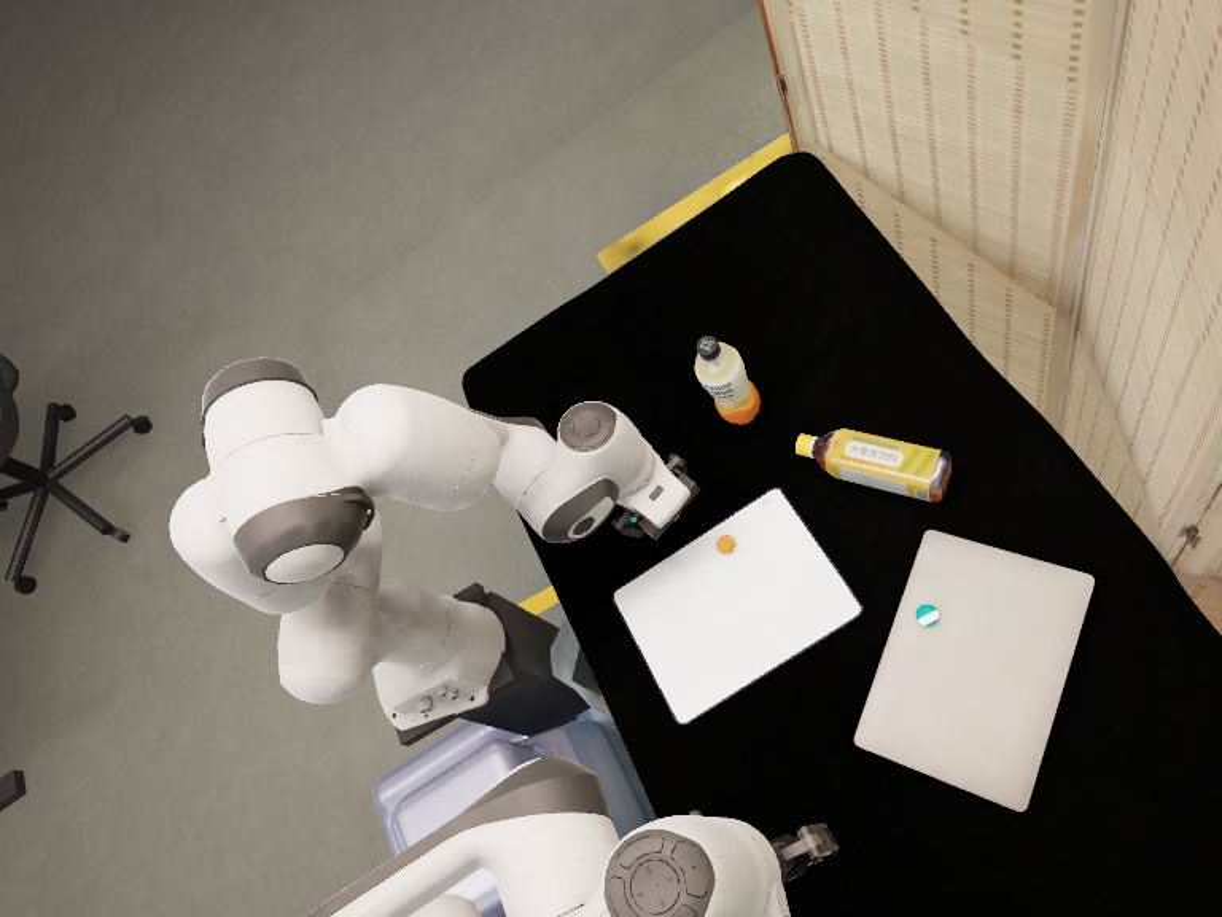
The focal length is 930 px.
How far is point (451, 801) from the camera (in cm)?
132.6
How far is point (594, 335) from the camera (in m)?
1.581
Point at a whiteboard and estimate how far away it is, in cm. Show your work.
Location: (697, 626)
Edge pixels: (644, 661), (822, 548)
Apparent size = √((822 − 644)² + (661 − 548)²) = 211 px
Real size ≈ 29.9 cm
Distance from the camera = focal length × real size ÷ apparent size = 930 × 29.9 ÷ 211 = 131.8 cm
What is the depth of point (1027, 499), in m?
1.234
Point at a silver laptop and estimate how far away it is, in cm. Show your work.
Location: (993, 723)
Edge pixels: (938, 779), (1007, 550)
Apparent size = √((1007 − 938)² + (779 − 550)²) = 239 px
Real size ≈ 30.1 cm
Distance from the camera = focal length × real size ÷ apparent size = 930 × 30.1 ÷ 239 = 117.1 cm
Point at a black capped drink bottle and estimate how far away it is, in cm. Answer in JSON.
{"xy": [737, 398], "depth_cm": 133.8}
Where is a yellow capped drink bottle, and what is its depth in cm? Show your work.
Location: (928, 475)
Edge pixels: (811, 444), (948, 479)
Apparent size = √((948 − 811)² + (479 − 444)²) = 141 px
Real size ≈ 19.0 cm
Distance from the camera = focal length × real size ÷ apparent size = 930 × 19.0 ÷ 141 = 125.3 cm
